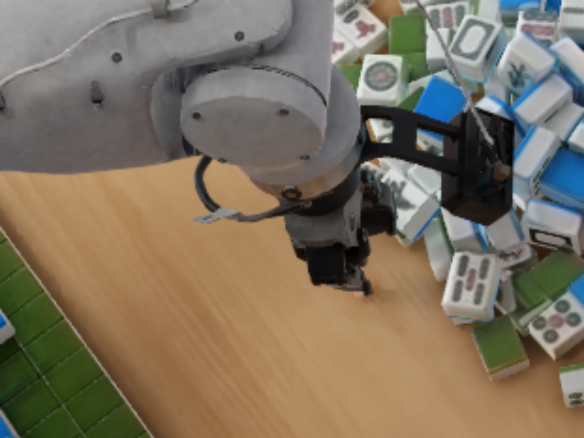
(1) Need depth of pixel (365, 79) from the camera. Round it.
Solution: 104 cm
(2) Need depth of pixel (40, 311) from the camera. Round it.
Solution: 104 cm
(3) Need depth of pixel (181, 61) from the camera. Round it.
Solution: 70 cm
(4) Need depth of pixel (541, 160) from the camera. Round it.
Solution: 96 cm
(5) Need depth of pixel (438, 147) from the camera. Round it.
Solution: 100 cm
